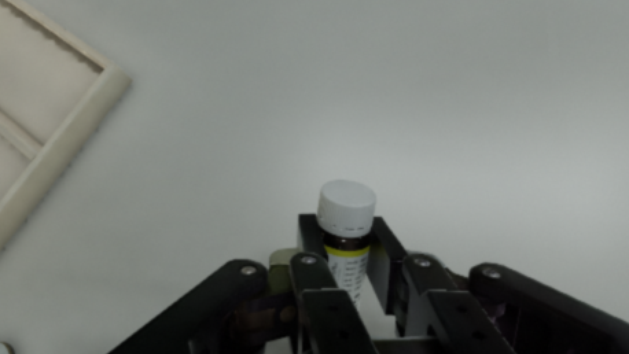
Operator: As seen in the photo, which lies farther from the camera: the beige tray at pixel (14,65) or the spot at (48,287)? Answer in JSON.
Robot: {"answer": "beige tray at pixel (14,65)"}
Operator: As seen in the photo, which lies farther from the camera: the spot at (133,120) or the spot at (609,217)? Answer in JSON.
Robot: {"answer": "spot at (133,120)"}
Operator: As seen in the photo, which lies farther from the camera: the spot at (195,155) or the spot at (440,324)? Answer in JSON.
Robot: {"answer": "spot at (195,155)"}
Operator: i need the depth for the spot at (389,54)
In inches, please. Answer in JSON.
Robot: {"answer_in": 11.7}
Operator: What is the Euclidean distance between the spot at (389,63) and the beige tray at pixel (14,65), in inches? Answer in JSON.
Robot: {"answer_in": 12.8}
Operator: The spot at (195,155) and the spot at (440,324): distance, in inches? Answer in JSON.
Robot: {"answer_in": 9.3}
Operator: Along the viewing direction, how far away is the spot at (389,63), in inches? Answer in JSON.
Robot: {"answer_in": 11.6}
